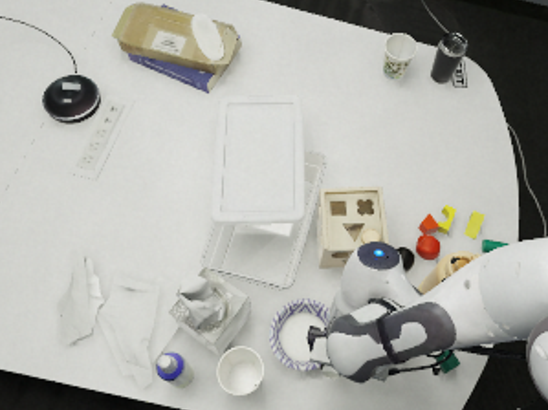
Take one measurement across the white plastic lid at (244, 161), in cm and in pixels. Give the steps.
Actual span: about 20.4 cm
Edges: (212, 161), (303, 161)
Span in the image = 303 - 212 = 91 px
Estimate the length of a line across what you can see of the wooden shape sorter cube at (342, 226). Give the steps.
Actual span: about 14.9 cm
Edges: (317, 229), (386, 223)
Span in the image = sqrt((386 - 317)^2 + (229 - 223)^2) = 69 px
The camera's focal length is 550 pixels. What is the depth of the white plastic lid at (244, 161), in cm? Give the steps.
Depth = focal length * actual span / span in the image = 550 * 20.4 / 91 = 123.3 cm
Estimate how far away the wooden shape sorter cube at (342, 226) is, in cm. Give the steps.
Depth = focal length * actual span / span in the image = 550 * 14.9 / 69 = 118.8 cm
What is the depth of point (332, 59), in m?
1.55
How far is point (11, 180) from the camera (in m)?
1.30
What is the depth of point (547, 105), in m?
2.42
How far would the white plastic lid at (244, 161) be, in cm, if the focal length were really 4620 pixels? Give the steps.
Depth = focal length * actual span / span in the image = 4620 * 20.4 / 91 = 1035.7 cm
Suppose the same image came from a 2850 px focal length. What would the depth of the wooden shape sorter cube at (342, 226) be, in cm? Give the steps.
Depth = focal length * actual span / span in the image = 2850 * 14.9 / 69 = 615.4 cm
